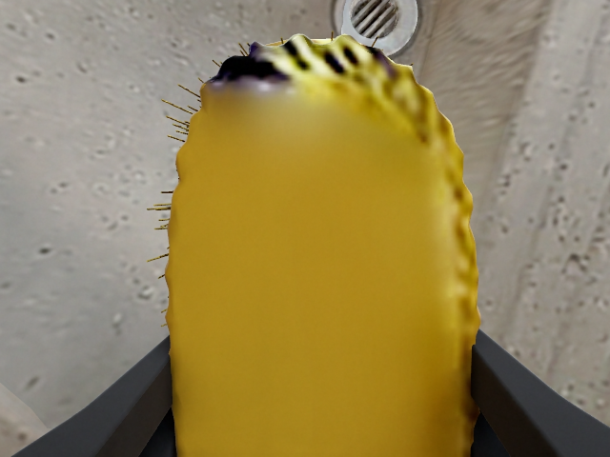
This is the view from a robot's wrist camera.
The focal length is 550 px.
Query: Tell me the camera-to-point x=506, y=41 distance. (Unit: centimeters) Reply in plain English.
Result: The depth of point x=506, y=41 is 25.2 centimeters.
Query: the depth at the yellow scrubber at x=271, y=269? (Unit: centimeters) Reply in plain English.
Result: Relative to the camera, the yellow scrubber at x=271, y=269 sits at a depth of 9.7 centimeters.
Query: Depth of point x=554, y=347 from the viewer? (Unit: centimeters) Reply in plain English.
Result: Point x=554, y=347 appears at a camera distance of 22.6 centimeters.
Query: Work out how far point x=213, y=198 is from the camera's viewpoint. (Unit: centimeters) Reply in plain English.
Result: Relative to the camera, point x=213, y=198 sits at a depth of 9.6 centimeters.
